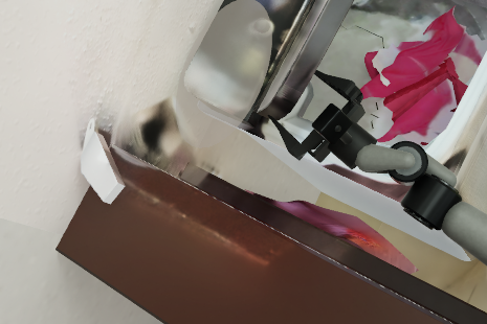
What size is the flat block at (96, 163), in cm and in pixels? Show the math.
Physical span ≈ 10.0 cm
Edge pixels: (87, 143), (112, 201)
Span in the image = sqrt((112 - 87)^2 + (201 - 143)^2) = 63 px
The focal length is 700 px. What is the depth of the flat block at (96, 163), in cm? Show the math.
Distance from the camera = focal length * physical span / span in the image = 700 * 10.0 / 63 = 111.1 cm
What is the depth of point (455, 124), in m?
1.05
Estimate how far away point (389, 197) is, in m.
1.06
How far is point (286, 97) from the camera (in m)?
0.92
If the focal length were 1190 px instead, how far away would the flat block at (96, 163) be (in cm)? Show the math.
Distance from the camera = focal length * physical span / span in the image = 1190 * 10.0 / 63 = 188.9 cm
